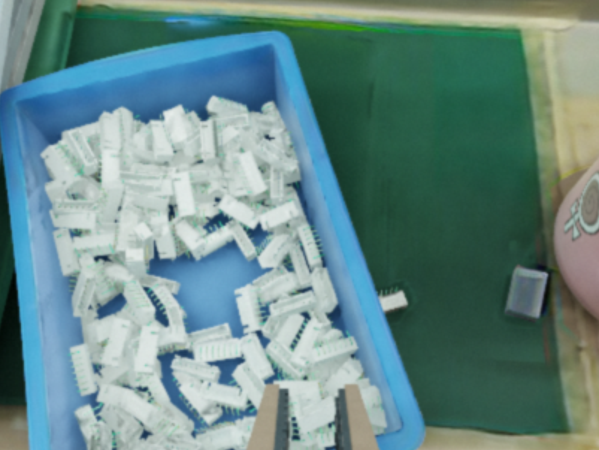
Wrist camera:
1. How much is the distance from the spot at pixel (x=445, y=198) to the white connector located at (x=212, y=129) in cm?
Around 12.2 centimeters.
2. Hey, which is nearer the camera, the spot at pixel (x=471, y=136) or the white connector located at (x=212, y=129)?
The white connector located at (x=212, y=129).
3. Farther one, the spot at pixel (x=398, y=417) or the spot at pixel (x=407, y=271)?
The spot at pixel (x=407, y=271).
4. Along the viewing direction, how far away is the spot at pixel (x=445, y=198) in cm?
Around 32.9 centimeters.
